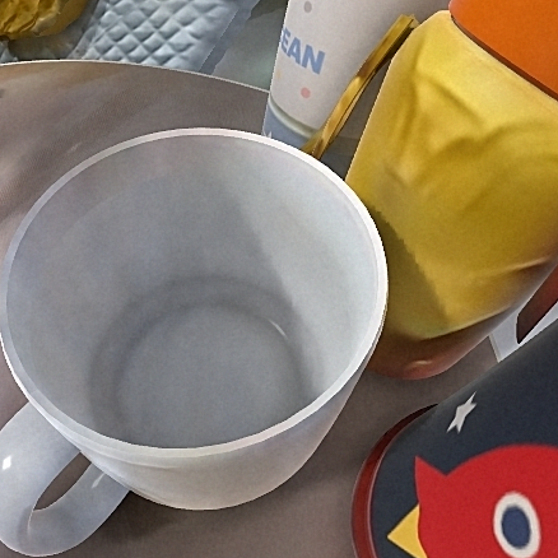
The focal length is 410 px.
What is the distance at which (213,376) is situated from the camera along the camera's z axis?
0.144 m

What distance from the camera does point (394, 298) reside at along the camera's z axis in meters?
0.121

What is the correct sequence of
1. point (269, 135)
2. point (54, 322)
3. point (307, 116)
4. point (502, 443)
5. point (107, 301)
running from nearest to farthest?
point (502, 443)
point (54, 322)
point (107, 301)
point (307, 116)
point (269, 135)

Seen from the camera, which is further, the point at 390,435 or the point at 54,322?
the point at 390,435

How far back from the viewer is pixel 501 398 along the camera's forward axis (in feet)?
0.224

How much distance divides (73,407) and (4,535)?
0.043 metres

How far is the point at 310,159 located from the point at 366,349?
51 millimetres

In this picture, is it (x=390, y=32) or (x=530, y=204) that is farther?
(x=390, y=32)

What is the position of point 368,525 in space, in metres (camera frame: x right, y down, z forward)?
(0.027, 0.077, 0.109)

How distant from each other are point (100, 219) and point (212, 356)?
67 mm

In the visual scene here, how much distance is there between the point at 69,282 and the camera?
0.103m

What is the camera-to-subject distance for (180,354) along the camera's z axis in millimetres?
147

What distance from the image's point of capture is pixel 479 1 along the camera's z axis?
6.8 cm

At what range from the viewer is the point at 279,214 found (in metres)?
0.120

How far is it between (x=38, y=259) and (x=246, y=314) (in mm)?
90

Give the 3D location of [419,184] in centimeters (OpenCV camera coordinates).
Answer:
(3.4, -2.3, 9.3)

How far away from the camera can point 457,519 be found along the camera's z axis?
2.59 inches

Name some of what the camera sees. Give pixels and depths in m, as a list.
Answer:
- navy flask (505, 507): 0.053 m
- white mug (119, 336): 0.142 m
